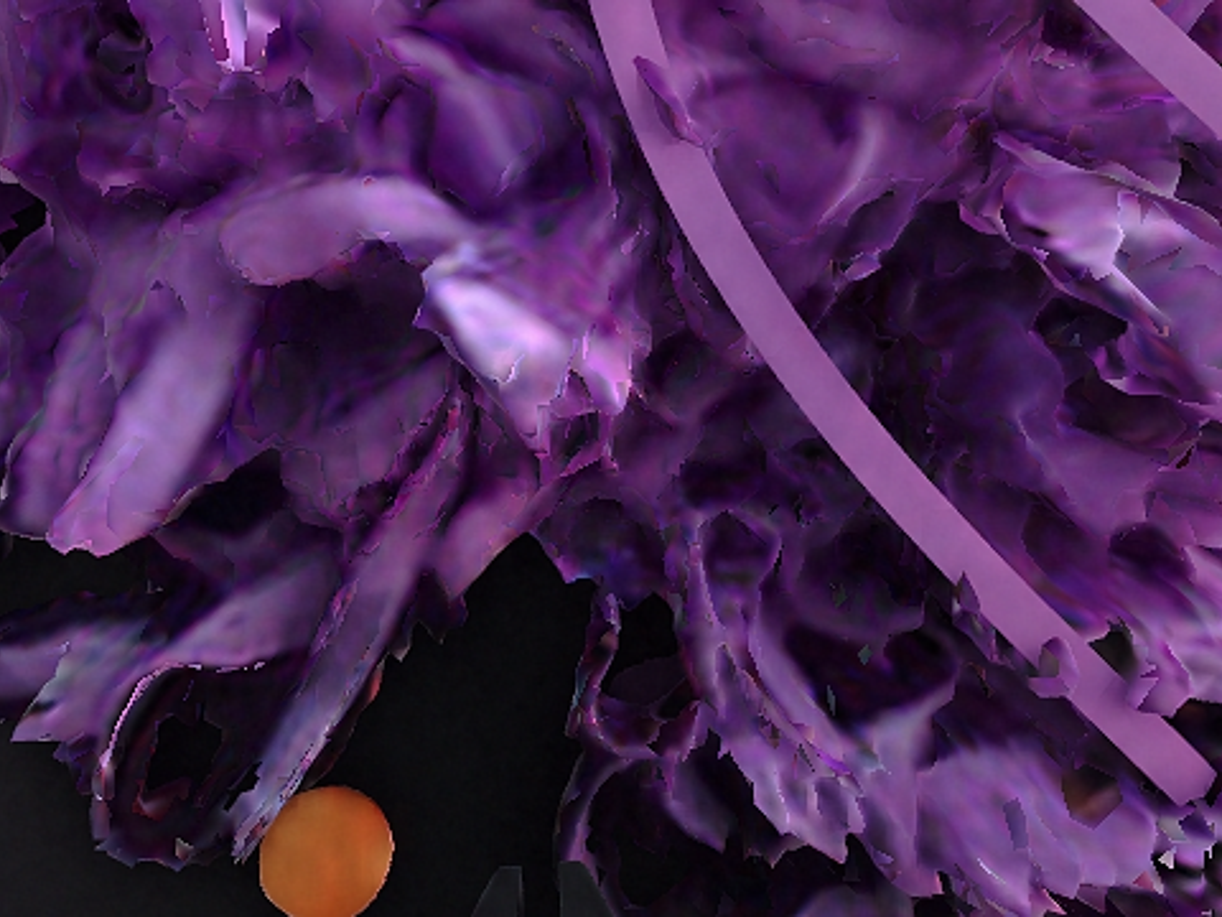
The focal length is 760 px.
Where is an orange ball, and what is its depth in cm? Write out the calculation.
Location: (314, 862)
Edge pixels: (259, 850), (391, 850)
Size in pixels = 391 - 259 = 132 px
Actual size ≈ 2.1 cm
Distance = focal length · actual size / size in pixels = 760 · 2.1 / 132 = 12.1 cm
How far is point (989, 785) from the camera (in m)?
0.13
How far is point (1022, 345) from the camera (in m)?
0.13
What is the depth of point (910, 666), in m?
0.13
